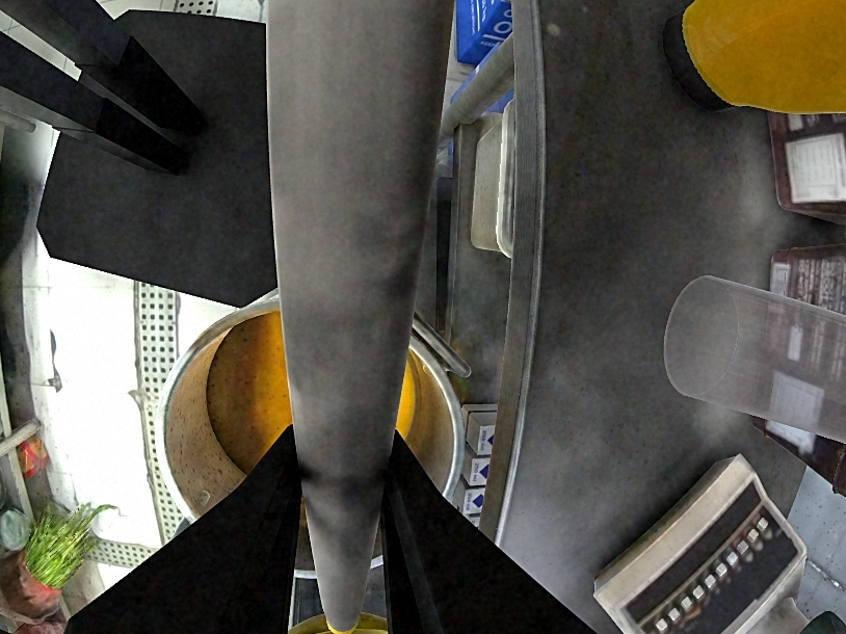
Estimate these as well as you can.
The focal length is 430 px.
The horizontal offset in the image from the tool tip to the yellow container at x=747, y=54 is 224 millimeters to the right.
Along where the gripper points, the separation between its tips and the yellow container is 120 millimeters.
